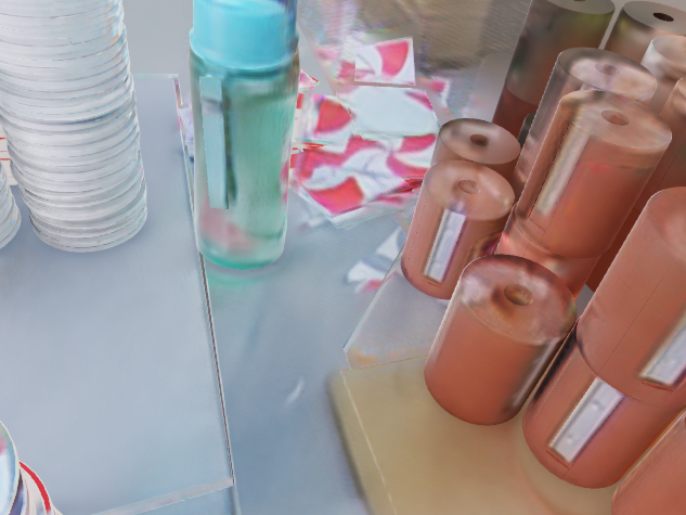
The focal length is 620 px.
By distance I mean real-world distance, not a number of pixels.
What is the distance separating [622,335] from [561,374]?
65 mm

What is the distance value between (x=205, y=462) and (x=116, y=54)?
29.6 centimetres

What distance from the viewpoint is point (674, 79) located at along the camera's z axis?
52.1cm

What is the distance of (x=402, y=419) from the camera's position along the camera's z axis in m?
0.446

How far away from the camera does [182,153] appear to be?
0.657 meters

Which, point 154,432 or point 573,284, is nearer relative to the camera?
point 154,432

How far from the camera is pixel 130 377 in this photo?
17.76 inches

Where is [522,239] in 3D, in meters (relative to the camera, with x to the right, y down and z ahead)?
(0.142, -0.014, 0.485)

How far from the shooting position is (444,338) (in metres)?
0.430

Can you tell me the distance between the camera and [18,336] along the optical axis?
1.524 feet

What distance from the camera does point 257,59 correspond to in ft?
1.278

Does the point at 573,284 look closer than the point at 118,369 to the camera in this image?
No

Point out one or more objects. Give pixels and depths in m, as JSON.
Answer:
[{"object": "copper-brown cylinder", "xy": [463, 373], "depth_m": 0.421}, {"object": "copper-orange cylinder", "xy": [596, 179], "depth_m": 0.423}]

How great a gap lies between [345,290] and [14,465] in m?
0.308

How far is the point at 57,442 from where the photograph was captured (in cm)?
40.8

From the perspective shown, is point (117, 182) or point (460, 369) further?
point (117, 182)

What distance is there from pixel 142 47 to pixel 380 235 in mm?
444

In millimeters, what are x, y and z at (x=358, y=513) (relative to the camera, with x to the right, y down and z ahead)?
(10, 163, 394)
